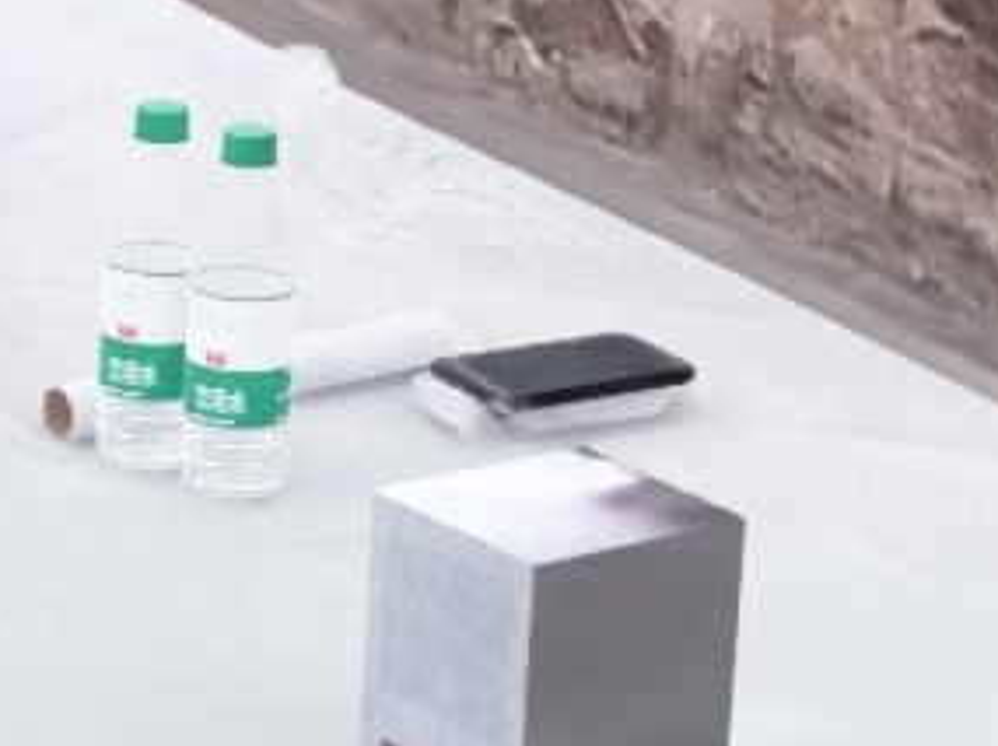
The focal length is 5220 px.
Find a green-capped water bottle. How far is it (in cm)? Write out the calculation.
Position in the image: (229, 369)
Edge pixels: (232, 496), (248, 168)
Size in the image = sqrt((248 - 232)^2 + (496 - 168)^2) = 328 px
Actual size: about 19.8 cm
Depth = focal length * actual size / size in the image = 5220 * 19.8 / 328 = 315.1 cm
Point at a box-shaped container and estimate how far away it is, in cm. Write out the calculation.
Position in the image: (506, 674)
Edge pixels: (364, 657), (735, 677)
Size in the image = sqrt((735 - 364)^2 + (677 - 657)^2) = 372 px
Actual size: about 18.5 cm
Depth = focal length * actual size / size in the image = 5220 * 18.5 / 372 = 259.6 cm
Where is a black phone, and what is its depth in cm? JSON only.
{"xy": [572, 376], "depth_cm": 326.8}
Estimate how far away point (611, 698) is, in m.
2.571
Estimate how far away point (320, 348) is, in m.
3.312
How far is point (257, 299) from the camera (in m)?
3.078
